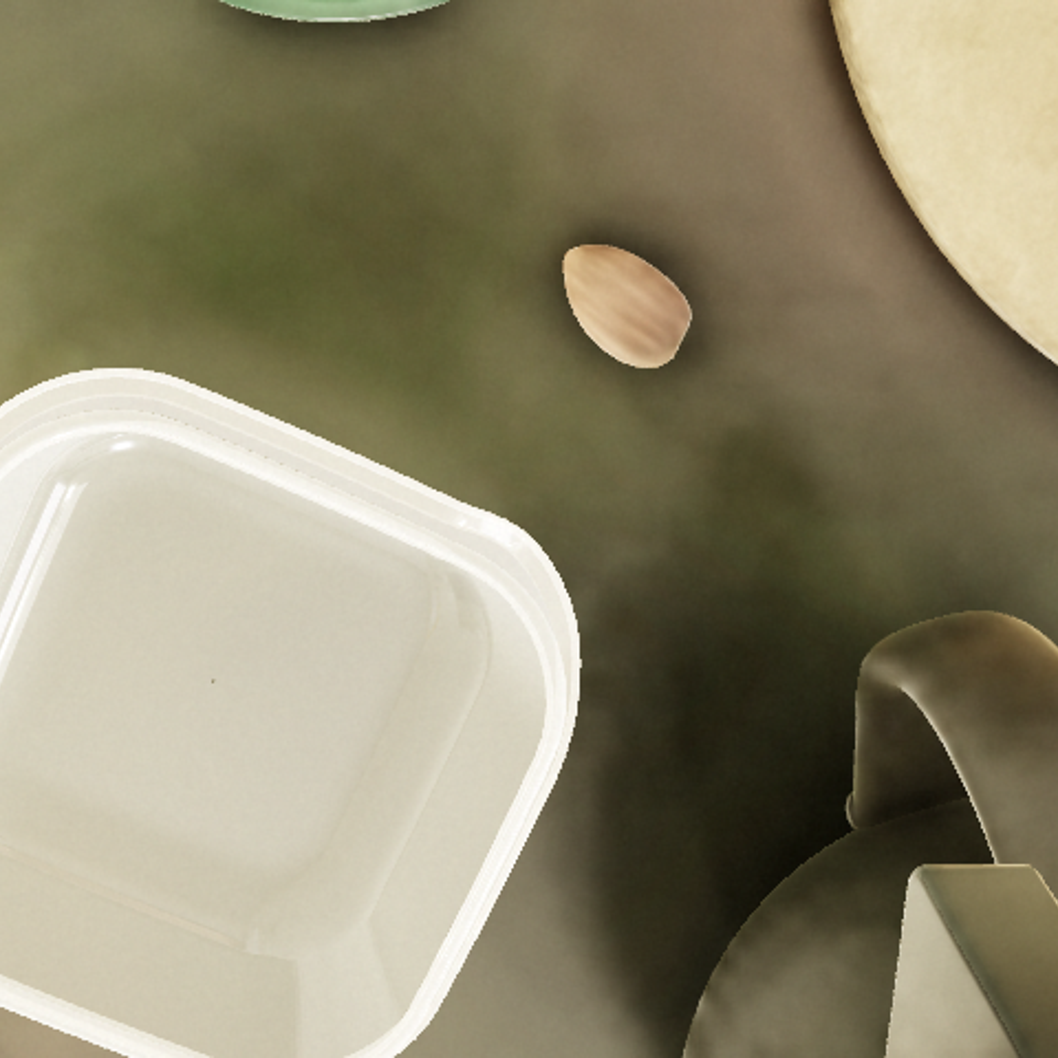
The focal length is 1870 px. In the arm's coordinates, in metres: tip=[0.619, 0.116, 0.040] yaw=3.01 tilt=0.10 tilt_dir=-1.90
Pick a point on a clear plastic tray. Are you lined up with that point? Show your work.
Clear plastic tray: at (7, 757)
Going straight down, the gripper lands at: (262, 471)
Error right in the image ≈ -0.039 m
Error up in the image ≈ -0.051 m
Image right, in the arm's axes = (cos(yaw), sin(yaw)) = (cos(3.01), sin(3.01)) = (-0.991, 0.131)
Image up, in the arm's axes = (-sin(yaw), cos(yaw)) = (-0.131, -0.991)
Move = error right × image right + error up × image up = -0.039 × (-0.991, 0.131) + (-0.051) × (-0.131, -0.991) = (0.045, 0.045) m
Goal = tip + move = (0.619, 0.116) + (0.045, 0.045) = (0.664, 0.161) m
Distance to move = √(0.045² + 0.045²) = 0.064 m
Lined up (within 0.02 m)? 0.064 ≥ 0.02, so no
